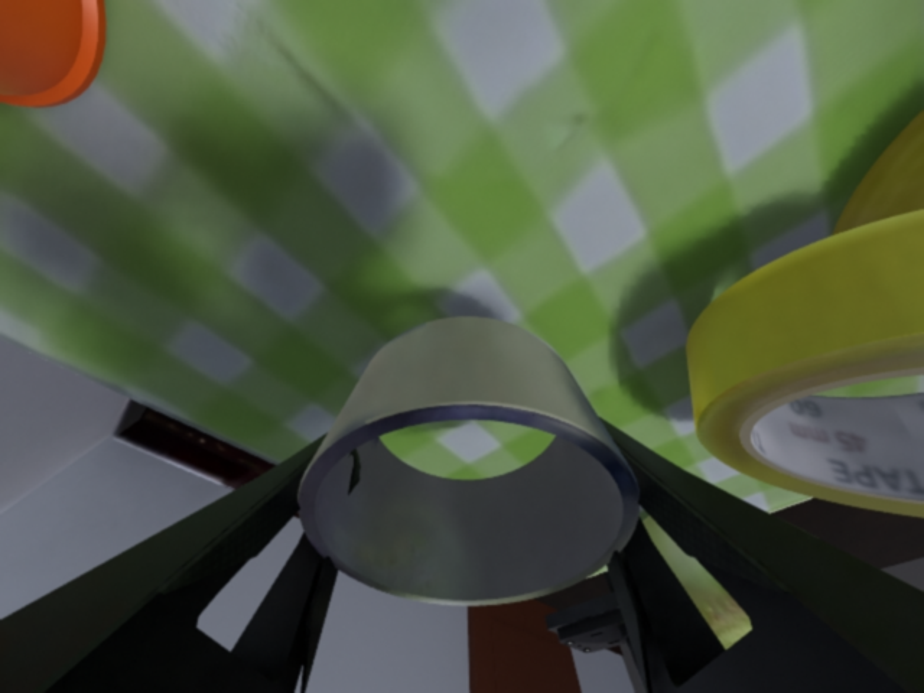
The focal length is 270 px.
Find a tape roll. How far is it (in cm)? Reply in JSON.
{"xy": [416, 513], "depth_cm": 10.6}
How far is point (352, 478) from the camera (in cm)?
8.9
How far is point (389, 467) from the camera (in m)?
0.112
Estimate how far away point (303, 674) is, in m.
0.066
